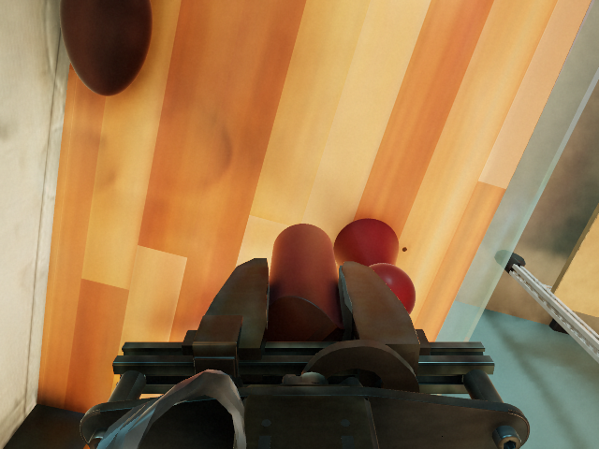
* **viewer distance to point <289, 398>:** 97 mm
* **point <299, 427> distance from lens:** 89 mm
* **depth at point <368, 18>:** 224 mm
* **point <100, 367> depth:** 297 mm
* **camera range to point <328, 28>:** 226 mm
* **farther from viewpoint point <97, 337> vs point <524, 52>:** point <97, 337>
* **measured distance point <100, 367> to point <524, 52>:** 318 mm
